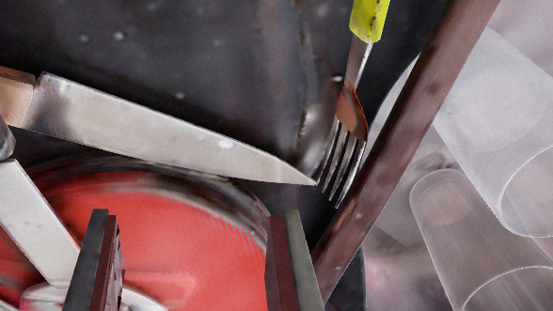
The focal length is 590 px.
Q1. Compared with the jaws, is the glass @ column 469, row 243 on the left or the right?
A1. right

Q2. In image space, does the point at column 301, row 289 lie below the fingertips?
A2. yes

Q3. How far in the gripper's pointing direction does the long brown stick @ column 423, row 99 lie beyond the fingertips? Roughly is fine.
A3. 9 cm

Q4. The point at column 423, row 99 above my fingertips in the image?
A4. yes

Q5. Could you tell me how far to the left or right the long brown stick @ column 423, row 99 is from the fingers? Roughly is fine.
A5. right: 9 cm

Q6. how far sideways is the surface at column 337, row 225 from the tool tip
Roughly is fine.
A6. right: 6 cm

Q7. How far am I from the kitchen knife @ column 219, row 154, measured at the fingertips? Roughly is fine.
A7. 11 cm

